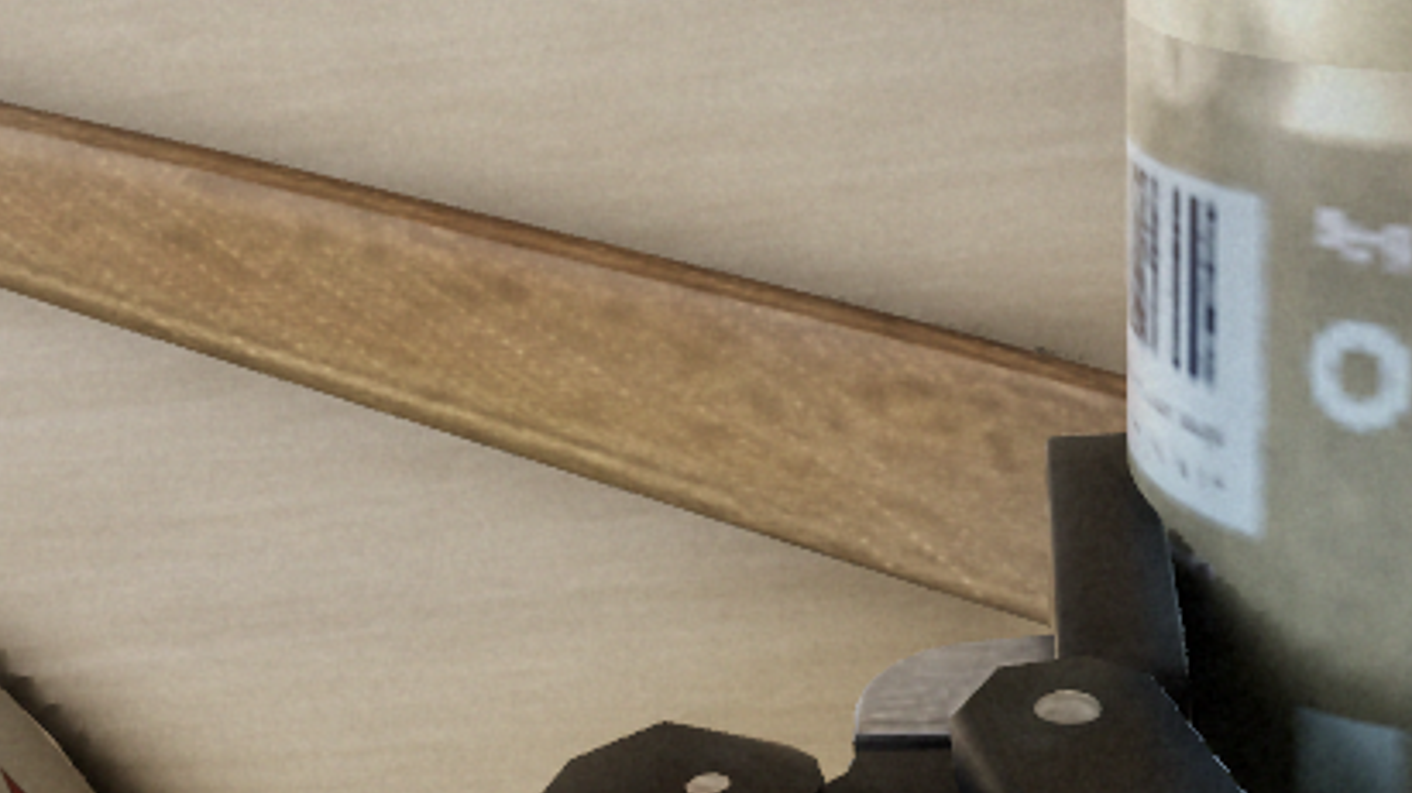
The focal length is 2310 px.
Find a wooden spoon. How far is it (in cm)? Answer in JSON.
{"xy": [778, 372], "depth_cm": 21.8}
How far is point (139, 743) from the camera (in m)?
0.267
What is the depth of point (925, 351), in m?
0.215
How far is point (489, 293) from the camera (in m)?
0.222
